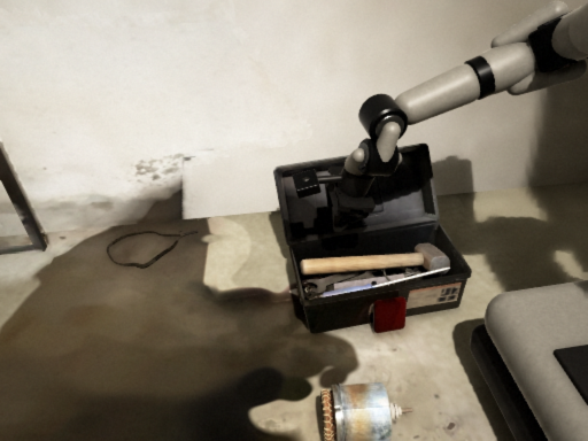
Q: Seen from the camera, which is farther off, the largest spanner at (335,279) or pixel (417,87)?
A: the largest spanner at (335,279)
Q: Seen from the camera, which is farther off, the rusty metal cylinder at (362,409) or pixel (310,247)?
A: pixel (310,247)
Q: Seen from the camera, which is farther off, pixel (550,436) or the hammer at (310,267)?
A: the hammer at (310,267)
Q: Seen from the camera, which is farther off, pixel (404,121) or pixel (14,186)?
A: pixel (14,186)
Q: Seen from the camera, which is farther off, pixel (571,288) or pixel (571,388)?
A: pixel (571,288)
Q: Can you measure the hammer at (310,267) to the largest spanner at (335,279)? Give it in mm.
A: ~72 millimetres
